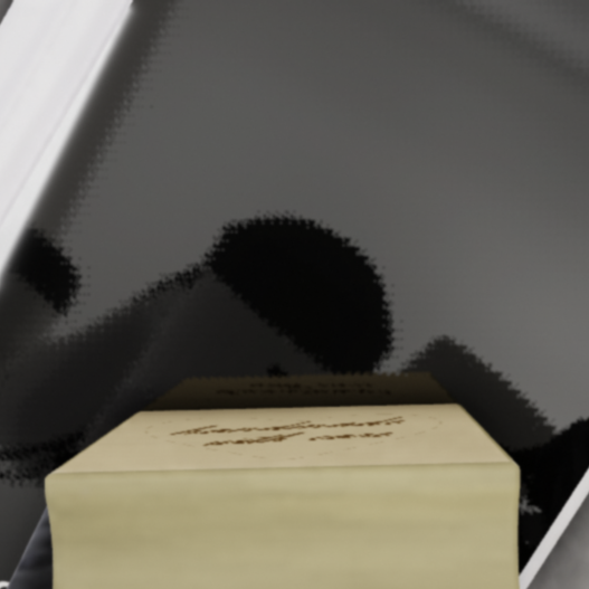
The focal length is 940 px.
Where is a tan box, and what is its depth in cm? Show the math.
Location: (307, 509)
Endpoints: (51, 535), (517, 524)
Size in the image = √((517 - 51)² + (535 - 524)²) = 466 px
True size ≈ 5.2 cm
Distance from the camera = focal length × true size / size in the image = 940 × 5.2 / 466 = 10.5 cm
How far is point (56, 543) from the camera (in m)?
0.105
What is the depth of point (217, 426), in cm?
13.3
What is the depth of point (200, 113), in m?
0.147
